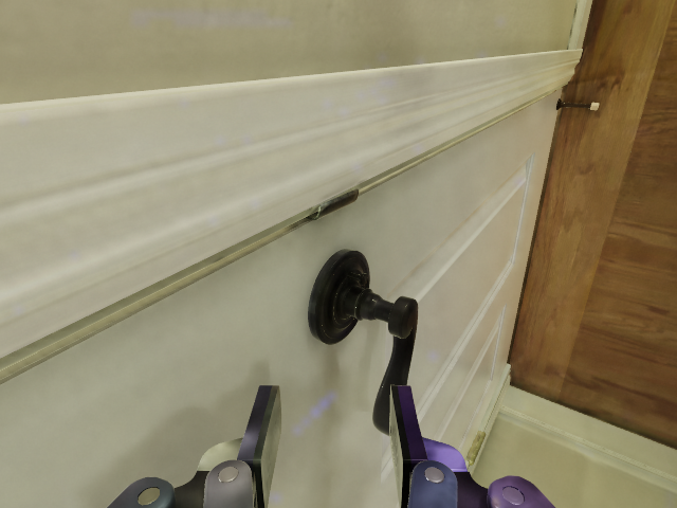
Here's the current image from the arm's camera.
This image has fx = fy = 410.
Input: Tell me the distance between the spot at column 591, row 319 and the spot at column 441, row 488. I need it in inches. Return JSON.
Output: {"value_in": 46.1}
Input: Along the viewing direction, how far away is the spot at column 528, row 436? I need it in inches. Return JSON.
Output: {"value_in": 44.6}
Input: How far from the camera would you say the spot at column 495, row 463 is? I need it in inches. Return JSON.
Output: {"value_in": 41.9}
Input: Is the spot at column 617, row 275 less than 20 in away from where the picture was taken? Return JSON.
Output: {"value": false}
